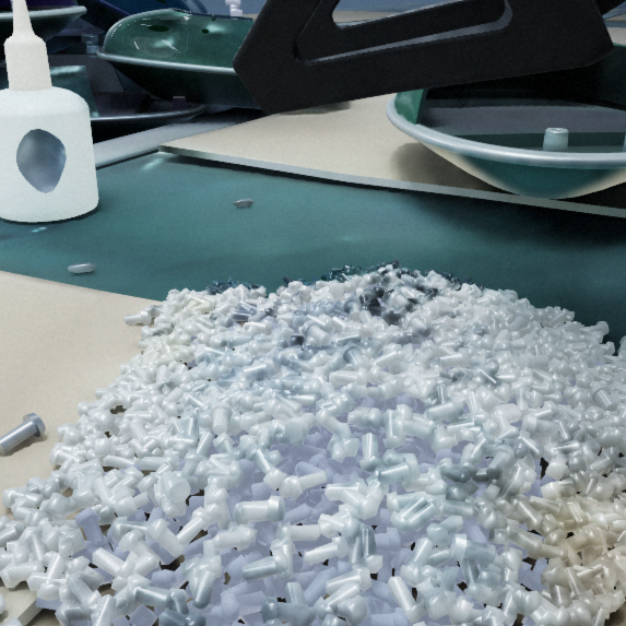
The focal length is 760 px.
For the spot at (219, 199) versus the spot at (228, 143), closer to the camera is the spot at (219, 199).
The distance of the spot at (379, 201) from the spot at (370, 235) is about 5.4 cm.
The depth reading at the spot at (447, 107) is 41.6 cm.
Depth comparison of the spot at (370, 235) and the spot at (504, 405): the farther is the spot at (370, 235).
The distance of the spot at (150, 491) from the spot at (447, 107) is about 32.6 cm.
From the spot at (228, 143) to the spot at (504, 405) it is 33.6 cm.
